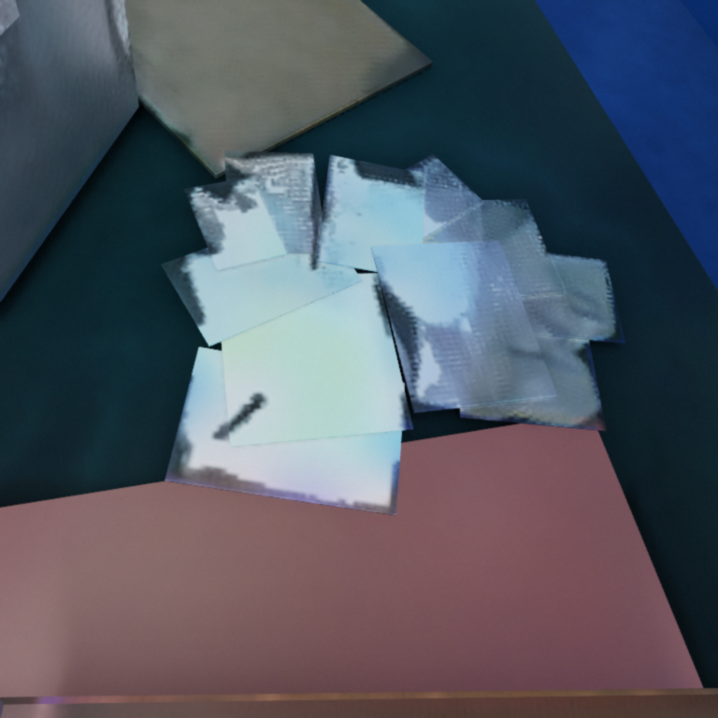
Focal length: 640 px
How far back from the lens is the spot at (x=306, y=432), in inches?
5.9
what depth is the spot at (x=516, y=620) at
Use inches.
5.5
I'd like the distance from the camera to the spot at (x=474, y=370). Use inches.
6.4
Let me know the depth of the spot at (x=104, y=509). Use inches.
5.3
